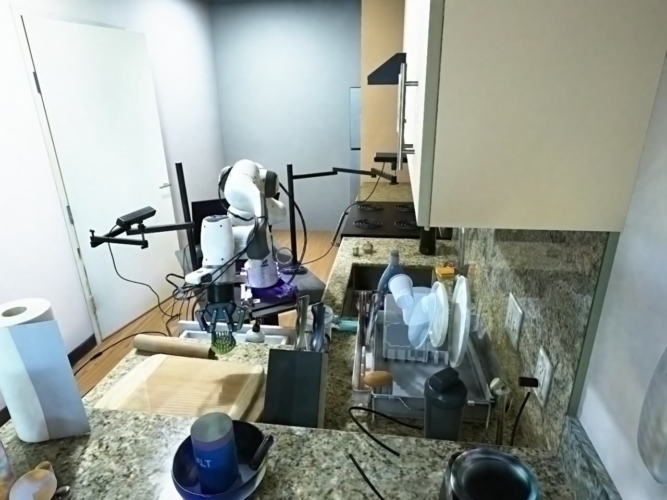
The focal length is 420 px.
[request] How far into the scene is the wall cupboard door at <425, 144>, counting from the camera? Tell me briefly.
[reply] 64.7 cm from the camera.
[request] From where the camera sits, does the large white plate at <459, 324> lie nearer than the surface at <476, 497>? (yes/no)
[reply] No
[request] Depth to the green scrub brush at <222, 340>, please. Tell me briefly.
[reply] About 118.1 cm.
[request] What is the depth separation between the paper towel roll at <46, 390> and the surface at <12, 252>, the farther of the two? Tell me briefly.
[reply] 140.7 cm.
[request] Is the blue can at <215, 465> nearer the camera than the knife at <317, 328>, or is it the reverse? Answer in a sentence.
[reply] That's the blue can.
[request] Please report the distance between the lens and the surface at <552, 285>. Answer in a sentence.
[reply] I'd estimate 88.1 cm.
